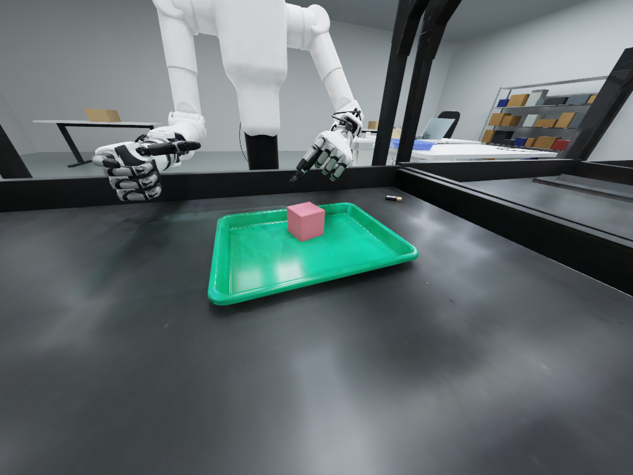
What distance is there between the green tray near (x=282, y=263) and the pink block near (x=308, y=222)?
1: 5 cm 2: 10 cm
2
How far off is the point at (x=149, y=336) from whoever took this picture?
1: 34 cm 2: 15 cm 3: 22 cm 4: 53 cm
3
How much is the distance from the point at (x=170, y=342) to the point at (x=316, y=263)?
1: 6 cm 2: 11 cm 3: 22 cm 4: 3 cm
3
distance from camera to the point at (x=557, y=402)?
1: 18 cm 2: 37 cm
1
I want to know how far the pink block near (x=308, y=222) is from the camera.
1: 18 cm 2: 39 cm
2
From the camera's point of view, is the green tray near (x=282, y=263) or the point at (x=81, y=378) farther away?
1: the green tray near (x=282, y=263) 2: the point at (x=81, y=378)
1
